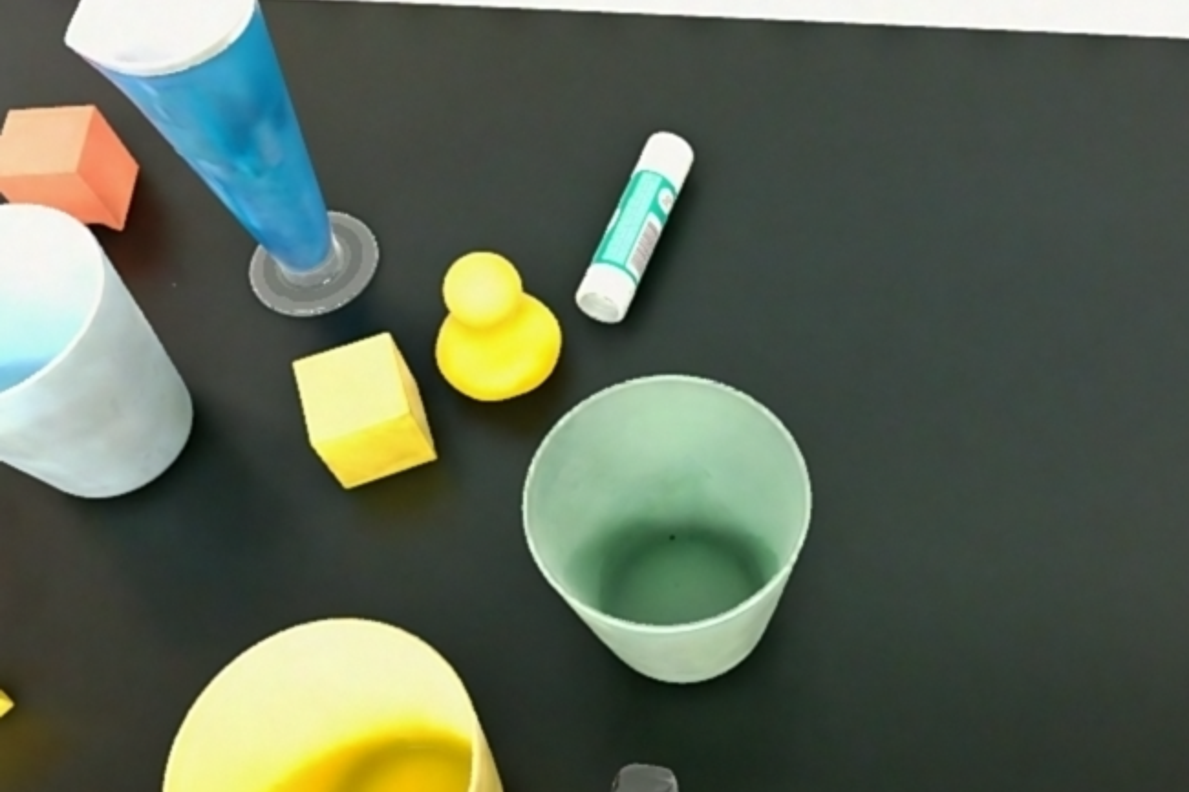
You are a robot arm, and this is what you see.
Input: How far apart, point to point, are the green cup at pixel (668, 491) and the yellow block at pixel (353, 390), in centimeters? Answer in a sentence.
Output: It's about 11.2 centimetres.
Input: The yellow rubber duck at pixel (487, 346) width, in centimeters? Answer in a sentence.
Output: I'd say 4.2 centimetres.
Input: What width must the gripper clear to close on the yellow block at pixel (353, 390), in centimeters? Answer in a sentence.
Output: That'd be about 4.2 centimetres.
